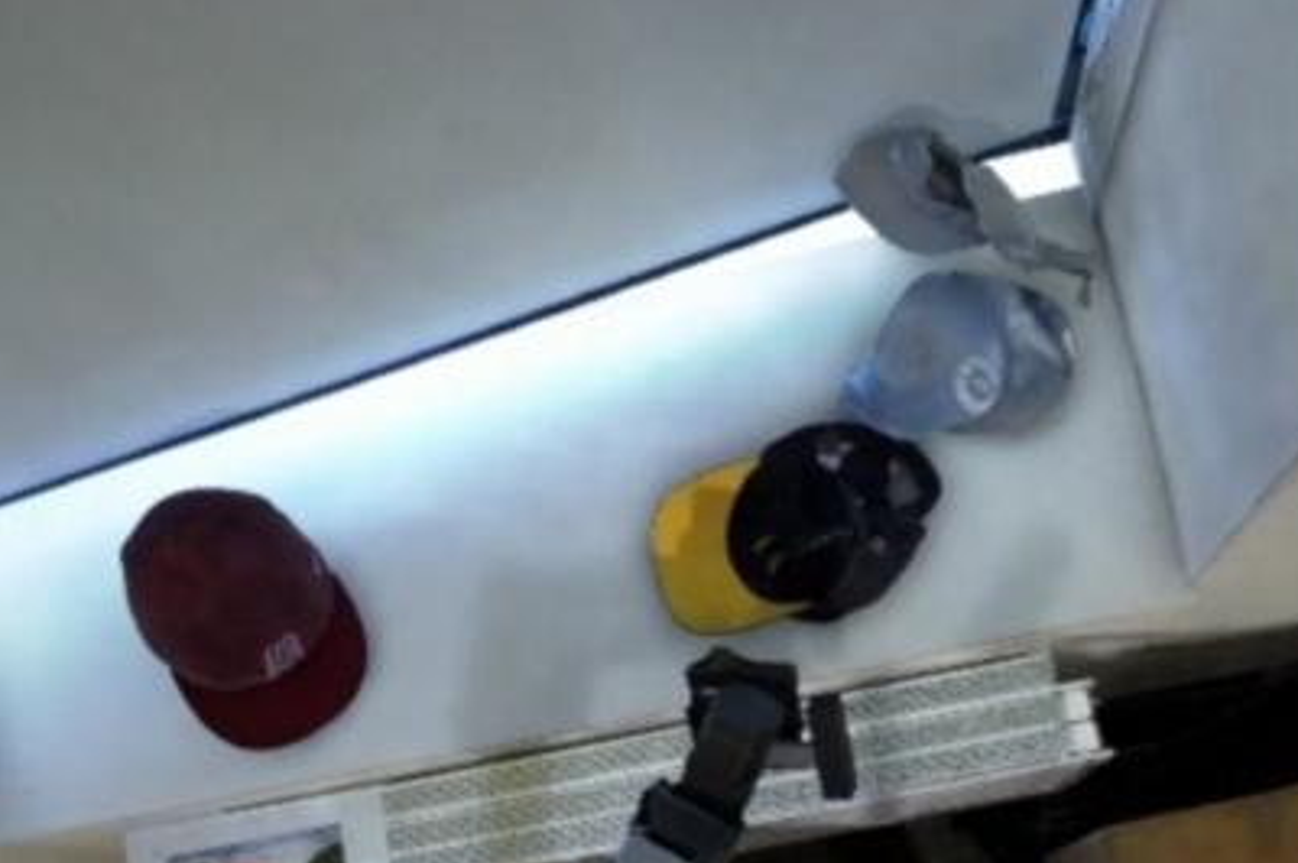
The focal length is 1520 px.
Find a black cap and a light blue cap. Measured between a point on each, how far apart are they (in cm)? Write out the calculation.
Black cap: pixel (728, 569), depth ≈ 149.1 cm
Light blue cap: pixel (955, 342), depth ≈ 144.1 cm
Gap across the image ≈ 30.3 cm
Depth gap = 149.1 − 144.1 = 5.0 cm
Total distance = √(gap across the image² + depth gap²) = √(30.3² + 5.0²) = 30.7 cm
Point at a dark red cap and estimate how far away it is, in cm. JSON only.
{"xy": [206, 585], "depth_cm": 135.9}
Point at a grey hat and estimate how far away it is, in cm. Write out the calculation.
Location: (923, 215)
Opposite edges: (854, 146), (1089, 303)
Apparent span = √((1089 − 854)² + (303 − 146)²) = 283 px
Real span ≈ 26.9 cm
Distance = focal length × real span / apparent span = 1520 × 26.9 / 283 = 144.5 cm
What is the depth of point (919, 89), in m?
1.357
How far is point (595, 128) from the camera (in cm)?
124.1
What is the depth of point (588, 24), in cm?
110.9
